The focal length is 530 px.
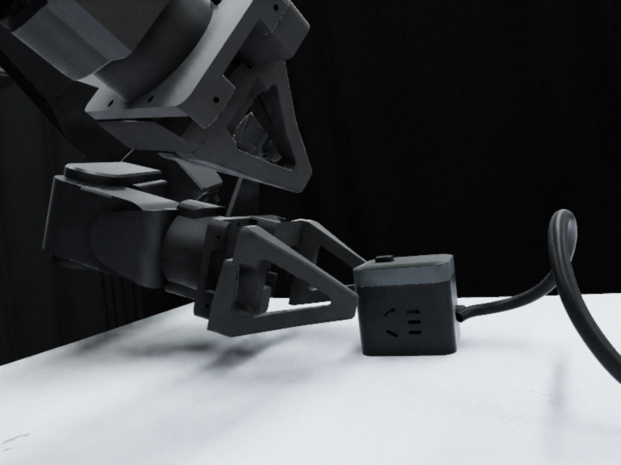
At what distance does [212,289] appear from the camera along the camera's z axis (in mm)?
346

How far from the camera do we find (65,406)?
306mm

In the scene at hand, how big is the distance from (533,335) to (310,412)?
17.3 cm

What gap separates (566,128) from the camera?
1.211 metres

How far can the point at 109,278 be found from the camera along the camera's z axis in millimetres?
1595

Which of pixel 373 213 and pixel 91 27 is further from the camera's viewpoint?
pixel 373 213

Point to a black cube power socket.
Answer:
(413,286)

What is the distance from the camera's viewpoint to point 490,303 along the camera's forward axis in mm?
336

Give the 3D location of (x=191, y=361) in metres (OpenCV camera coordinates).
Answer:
(-0.084, 0.090, 0.373)

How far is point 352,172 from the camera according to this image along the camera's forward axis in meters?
1.434

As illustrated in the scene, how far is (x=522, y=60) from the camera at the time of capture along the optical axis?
4.067 ft

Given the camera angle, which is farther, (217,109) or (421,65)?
(421,65)

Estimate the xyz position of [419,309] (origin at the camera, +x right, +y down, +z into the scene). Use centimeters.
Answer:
(6.6, 4.7, 32.5)

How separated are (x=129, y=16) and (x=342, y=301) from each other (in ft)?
0.627

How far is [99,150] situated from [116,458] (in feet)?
1.754

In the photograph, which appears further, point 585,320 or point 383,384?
point 383,384

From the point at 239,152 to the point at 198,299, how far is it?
13.0 centimetres

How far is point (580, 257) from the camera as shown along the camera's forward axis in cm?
123.8
